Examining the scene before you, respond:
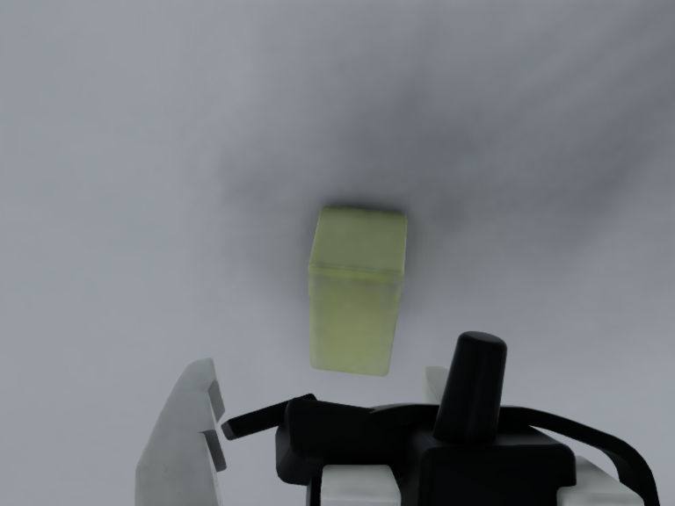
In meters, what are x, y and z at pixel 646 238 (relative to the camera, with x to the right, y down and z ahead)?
(0.069, -0.003, 0.135)

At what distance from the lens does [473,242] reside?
142mm

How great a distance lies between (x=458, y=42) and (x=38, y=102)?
3.42 inches

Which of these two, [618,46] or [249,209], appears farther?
[249,209]

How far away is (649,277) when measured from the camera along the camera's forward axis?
0.14 m

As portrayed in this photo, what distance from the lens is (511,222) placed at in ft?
0.45

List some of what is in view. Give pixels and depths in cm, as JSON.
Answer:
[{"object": "pale yellow block", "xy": [362, 255], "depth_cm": 12.8}]

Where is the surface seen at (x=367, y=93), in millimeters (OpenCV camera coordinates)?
(6, -31, 116)

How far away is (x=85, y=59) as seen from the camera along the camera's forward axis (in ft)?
0.39

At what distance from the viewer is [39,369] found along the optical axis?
0.22 metres

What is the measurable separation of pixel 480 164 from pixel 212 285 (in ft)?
0.27

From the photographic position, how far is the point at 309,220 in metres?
0.14

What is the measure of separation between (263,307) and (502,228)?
7.0 cm

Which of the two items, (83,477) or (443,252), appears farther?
(83,477)

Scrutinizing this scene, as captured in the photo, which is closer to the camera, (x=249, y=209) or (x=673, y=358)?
(x=249, y=209)

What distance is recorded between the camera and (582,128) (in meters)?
0.12

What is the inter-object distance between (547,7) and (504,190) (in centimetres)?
4.0

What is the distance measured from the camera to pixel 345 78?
11.5 cm
